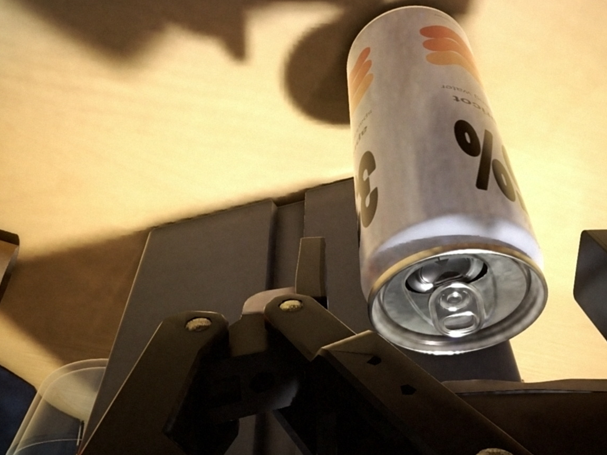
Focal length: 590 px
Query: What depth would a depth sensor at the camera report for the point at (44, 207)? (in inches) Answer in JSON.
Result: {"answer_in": 14.0}
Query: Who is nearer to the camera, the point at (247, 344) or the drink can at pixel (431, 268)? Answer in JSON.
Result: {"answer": "point at (247, 344)"}
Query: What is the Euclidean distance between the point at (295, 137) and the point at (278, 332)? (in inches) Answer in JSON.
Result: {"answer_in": 8.3}
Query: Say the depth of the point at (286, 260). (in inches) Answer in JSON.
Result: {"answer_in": 12.4}
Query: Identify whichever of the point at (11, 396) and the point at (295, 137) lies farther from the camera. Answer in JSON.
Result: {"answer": "point at (11, 396)"}
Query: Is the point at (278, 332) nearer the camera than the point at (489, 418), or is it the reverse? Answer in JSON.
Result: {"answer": "point at (489, 418)"}
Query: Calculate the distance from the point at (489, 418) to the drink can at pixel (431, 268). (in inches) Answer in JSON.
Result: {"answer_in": 3.5}
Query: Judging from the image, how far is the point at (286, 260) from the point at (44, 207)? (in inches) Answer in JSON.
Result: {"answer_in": 6.1}
